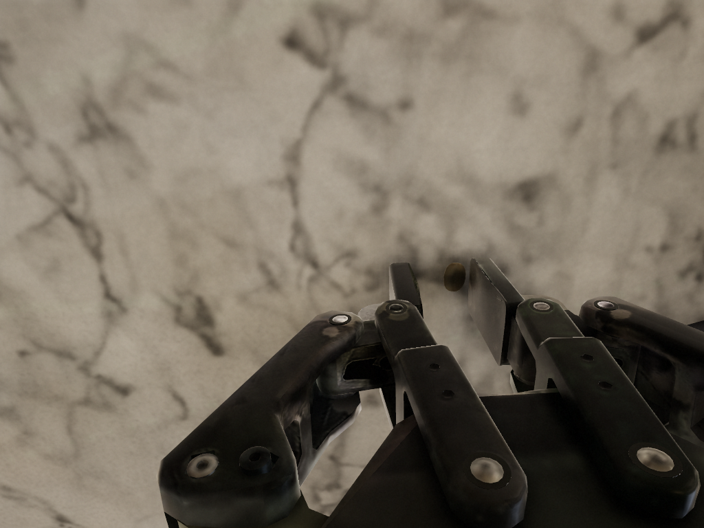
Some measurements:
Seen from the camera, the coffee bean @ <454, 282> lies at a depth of 6.9 inches.
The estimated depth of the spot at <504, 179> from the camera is 6.5 inches.
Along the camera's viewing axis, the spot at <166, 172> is 6.3 inches out.
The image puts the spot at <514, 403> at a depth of 3.8 inches.
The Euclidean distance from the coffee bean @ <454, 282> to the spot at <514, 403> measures 3.2 inches.
